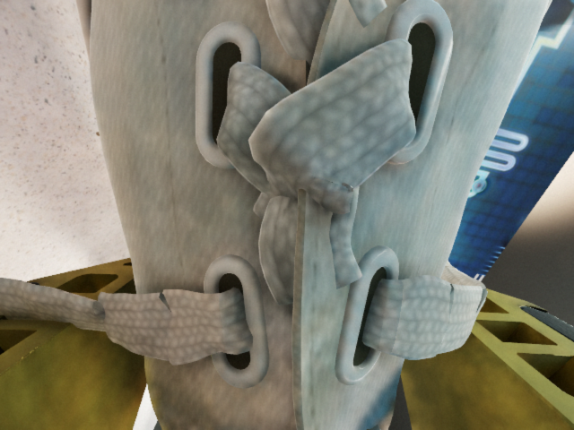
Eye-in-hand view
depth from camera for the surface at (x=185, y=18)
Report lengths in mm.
39 mm

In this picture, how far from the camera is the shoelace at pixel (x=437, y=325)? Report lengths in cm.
3.9 cm

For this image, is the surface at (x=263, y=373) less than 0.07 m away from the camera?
yes

